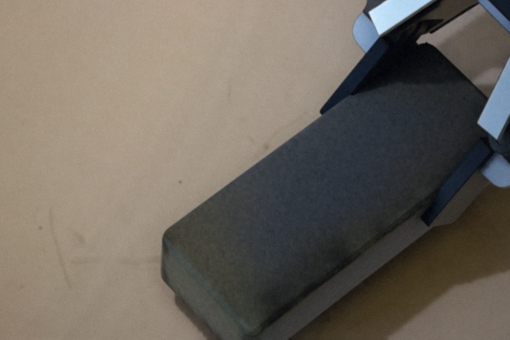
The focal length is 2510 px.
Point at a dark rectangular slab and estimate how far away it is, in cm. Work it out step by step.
Pixel: (373, 143)
Endpoints: (191, 310), (484, 94)
Size in pixels = sqrt((484 - 191)^2 + (310 - 94)^2) = 364 px
True size: about 13.0 cm
Distance from the camera = focal length * true size / size in pixels = 2510 * 13.0 / 364 = 89.6 cm
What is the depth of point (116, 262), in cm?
89.1
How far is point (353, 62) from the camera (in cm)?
93.9
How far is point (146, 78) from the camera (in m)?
0.929
